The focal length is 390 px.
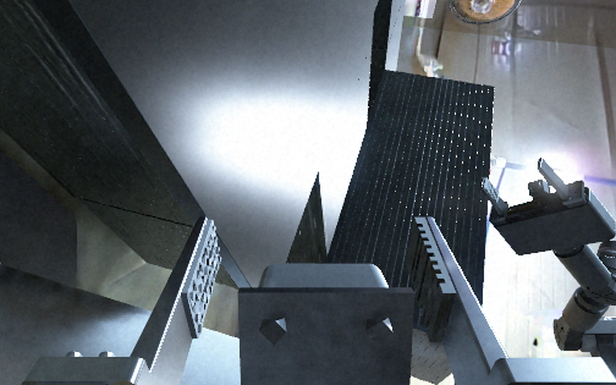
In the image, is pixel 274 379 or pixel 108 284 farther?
pixel 108 284

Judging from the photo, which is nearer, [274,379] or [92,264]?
[274,379]

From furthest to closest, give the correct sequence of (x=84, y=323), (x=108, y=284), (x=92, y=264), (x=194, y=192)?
(x=108, y=284)
(x=92, y=264)
(x=84, y=323)
(x=194, y=192)

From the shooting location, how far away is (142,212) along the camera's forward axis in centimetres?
86.1

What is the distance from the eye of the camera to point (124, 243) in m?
1.101

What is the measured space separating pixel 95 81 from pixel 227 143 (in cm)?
9.5

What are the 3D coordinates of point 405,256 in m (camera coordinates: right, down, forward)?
(0.195, 0.127, 0.772)

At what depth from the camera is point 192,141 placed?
0.645ft

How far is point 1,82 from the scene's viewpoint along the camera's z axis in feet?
1.918

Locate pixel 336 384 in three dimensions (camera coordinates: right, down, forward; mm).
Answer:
(5, 31, 61)

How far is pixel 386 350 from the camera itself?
0.060m

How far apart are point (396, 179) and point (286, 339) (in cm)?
84.7

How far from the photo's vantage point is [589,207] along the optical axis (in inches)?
21.17

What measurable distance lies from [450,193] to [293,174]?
1.841ft

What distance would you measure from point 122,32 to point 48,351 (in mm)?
505

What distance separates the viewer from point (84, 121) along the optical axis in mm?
606

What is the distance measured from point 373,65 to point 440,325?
1171 millimetres

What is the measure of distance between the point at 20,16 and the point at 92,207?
573 mm

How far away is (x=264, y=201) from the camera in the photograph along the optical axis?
32.1 cm

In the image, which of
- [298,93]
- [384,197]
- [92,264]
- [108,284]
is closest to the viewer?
[298,93]

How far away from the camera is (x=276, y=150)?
325 millimetres

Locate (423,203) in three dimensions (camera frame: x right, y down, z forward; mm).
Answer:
(251, 24, 838)

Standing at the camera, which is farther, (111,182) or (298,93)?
(111,182)
